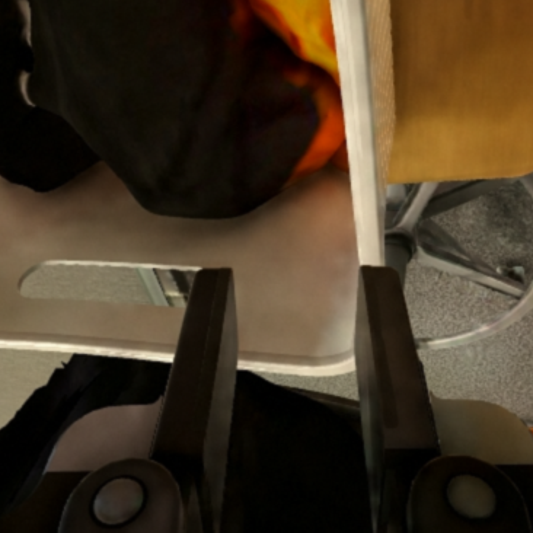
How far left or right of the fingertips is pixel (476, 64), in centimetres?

right: 9.5 cm

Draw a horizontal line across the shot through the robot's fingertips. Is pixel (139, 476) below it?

yes

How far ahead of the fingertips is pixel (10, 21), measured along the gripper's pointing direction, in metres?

about 0.221 m

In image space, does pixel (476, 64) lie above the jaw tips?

yes

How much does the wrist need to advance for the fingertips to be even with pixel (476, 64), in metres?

about 0.221 m

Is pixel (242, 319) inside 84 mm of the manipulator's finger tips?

no

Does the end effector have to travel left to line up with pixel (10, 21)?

yes

